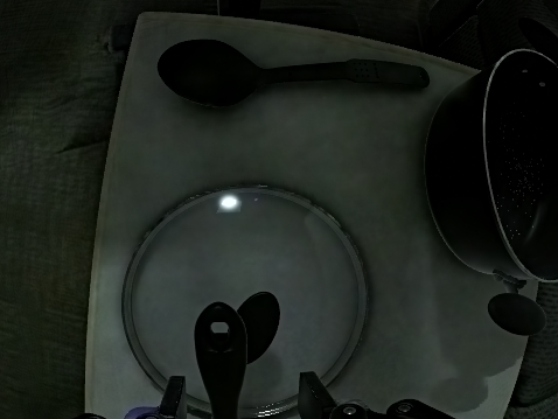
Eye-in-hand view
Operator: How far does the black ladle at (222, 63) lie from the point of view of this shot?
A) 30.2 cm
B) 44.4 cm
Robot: A
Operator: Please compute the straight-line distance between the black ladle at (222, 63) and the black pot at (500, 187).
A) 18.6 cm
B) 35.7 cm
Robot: B
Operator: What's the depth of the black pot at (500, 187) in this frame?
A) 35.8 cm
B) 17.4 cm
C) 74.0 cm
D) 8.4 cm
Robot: A
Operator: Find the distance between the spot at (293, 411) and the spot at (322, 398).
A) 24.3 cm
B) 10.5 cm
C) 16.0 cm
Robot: A
